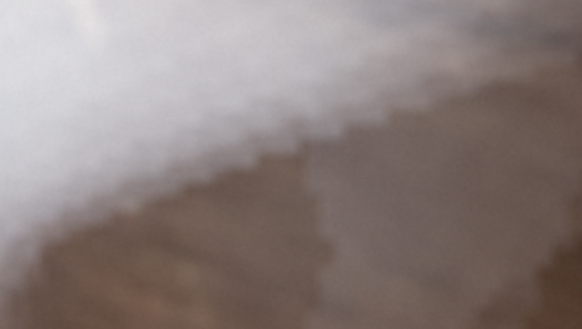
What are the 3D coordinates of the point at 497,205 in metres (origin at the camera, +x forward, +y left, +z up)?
(0.085, -0.014, -0.003)

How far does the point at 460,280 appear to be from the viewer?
0.284ft

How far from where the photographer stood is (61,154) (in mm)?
91

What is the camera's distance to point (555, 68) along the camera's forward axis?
8.2cm

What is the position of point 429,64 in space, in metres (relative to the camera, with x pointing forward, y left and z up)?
(0.084, -0.009, 0.006)

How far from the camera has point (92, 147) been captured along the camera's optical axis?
9.0 cm

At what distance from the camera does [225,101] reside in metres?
0.087

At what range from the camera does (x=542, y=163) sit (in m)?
0.084

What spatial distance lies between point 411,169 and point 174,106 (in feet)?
0.055

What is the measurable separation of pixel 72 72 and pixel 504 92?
0.030 m

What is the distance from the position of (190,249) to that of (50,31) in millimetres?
18

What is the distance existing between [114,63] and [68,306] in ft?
0.061

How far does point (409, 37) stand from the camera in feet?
0.274

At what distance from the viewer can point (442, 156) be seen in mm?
85

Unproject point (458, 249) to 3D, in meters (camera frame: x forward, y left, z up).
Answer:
(0.086, -0.011, -0.006)

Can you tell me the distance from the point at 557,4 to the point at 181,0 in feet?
0.081

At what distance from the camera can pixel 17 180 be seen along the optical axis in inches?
3.64
